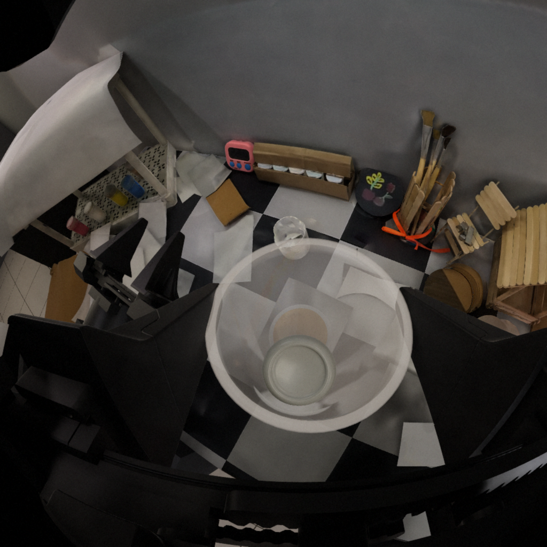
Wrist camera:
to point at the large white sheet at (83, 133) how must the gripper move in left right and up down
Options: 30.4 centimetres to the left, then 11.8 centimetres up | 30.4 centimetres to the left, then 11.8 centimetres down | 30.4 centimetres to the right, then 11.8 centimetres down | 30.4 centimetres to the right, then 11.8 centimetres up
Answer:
30.4 centimetres to the left, then 11.8 centimetres up
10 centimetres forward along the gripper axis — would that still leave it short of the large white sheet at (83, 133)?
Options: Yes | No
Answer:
Yes
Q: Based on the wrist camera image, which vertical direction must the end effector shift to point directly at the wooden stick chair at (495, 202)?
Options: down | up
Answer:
up
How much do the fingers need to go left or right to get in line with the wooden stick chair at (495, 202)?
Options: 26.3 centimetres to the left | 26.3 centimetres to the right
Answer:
26.3 centimetres to the right
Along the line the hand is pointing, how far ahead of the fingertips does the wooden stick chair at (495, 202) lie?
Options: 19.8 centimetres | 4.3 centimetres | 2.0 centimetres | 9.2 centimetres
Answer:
19.8 centimetres
